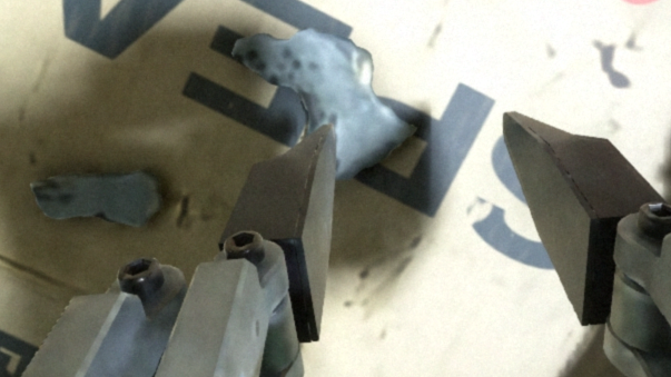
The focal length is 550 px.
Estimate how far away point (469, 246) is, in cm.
19.8
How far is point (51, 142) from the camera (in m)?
0.194
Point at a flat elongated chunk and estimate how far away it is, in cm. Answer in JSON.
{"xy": [67, 200], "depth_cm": 19.0}
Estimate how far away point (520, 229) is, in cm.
19.7
